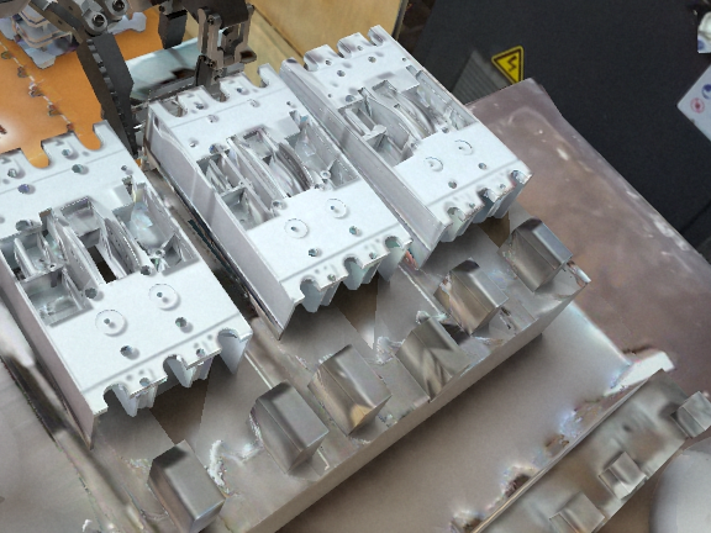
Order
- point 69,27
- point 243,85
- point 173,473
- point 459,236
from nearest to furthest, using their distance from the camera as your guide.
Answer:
point 173,473 < point 69,27 < point 243,85 < point 459,236

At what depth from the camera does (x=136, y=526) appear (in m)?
0.37

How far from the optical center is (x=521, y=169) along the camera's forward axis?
1.578ft

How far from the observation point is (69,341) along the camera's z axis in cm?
35.8

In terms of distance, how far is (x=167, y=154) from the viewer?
1.473ft

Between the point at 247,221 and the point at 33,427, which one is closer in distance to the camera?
the point at 33,427

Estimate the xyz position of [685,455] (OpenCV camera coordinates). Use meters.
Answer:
(0.203, 0.116, 0.527)

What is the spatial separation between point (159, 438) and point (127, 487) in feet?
0.08

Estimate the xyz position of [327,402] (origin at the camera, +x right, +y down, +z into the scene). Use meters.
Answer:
(-0.013, 0.065, 0.413)

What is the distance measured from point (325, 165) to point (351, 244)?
0.06 m

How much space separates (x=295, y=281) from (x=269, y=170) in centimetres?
6.4

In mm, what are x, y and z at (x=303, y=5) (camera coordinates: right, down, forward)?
(-45, -223, 742)

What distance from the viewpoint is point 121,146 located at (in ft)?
1.37

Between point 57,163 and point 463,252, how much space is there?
0.22 metres

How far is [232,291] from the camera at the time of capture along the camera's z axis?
439mm

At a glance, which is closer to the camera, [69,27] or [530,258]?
[69,27]

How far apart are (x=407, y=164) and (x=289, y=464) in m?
0.17

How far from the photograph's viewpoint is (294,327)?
0.44m

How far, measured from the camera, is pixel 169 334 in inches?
14.62

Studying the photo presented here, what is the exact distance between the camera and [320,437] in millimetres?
380

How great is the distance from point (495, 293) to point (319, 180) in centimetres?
10.9

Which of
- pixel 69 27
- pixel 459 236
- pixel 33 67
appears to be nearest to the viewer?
pixel 69 27

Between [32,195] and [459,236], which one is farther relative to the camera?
[459,236]
